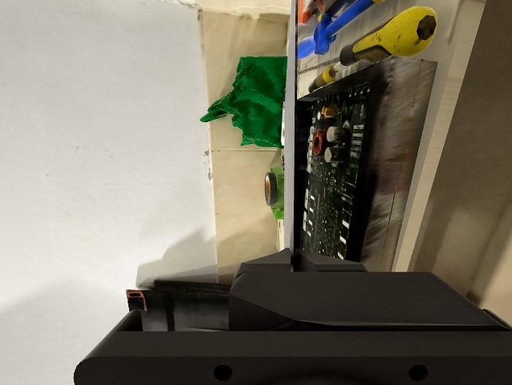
Tool tip moves 20 centimeters along its heading. Still short of the black tape roll afterwards?
[1] No
[2] Yes
Answer:
2
Which direction, left or right, aligns the end effector with the black tape roll?
[1] right
[2] left
Answer:
2
